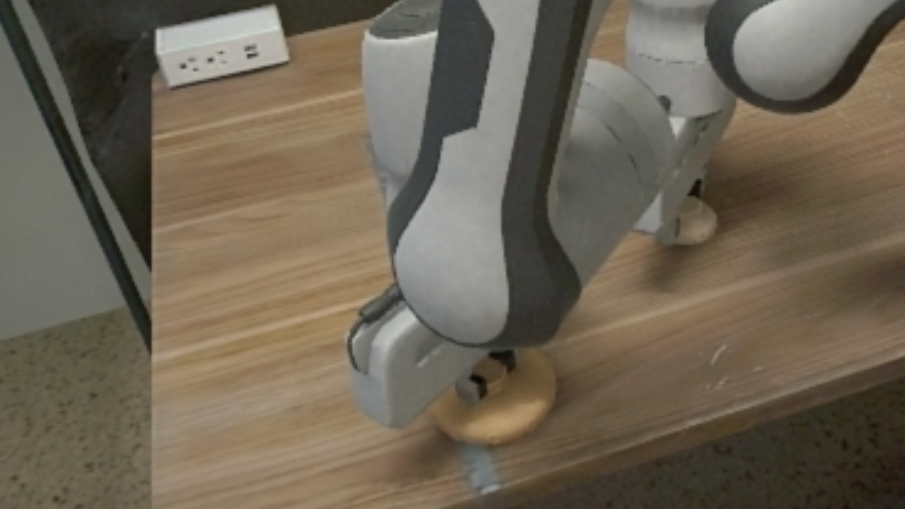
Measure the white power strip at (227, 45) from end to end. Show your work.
Physical span ~ 13.8 cm
Edges: (159, 61), (283, 33)
Span in the image = sqrt((283 - 159)**2 + (61 - 33)**2) = 127 px
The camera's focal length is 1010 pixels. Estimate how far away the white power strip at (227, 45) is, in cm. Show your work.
Distance = focal length * physical span / span in the image = 1010 * 13.8 / 127 = 109.7 cm
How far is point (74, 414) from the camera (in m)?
1.94
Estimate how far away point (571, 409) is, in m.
0.72
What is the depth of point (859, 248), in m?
0.83
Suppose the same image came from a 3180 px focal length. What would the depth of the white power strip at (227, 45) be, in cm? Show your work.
Distance = focal length * physical span / span in the image = 3180 * 13.8 / 127 = 345.5 cm
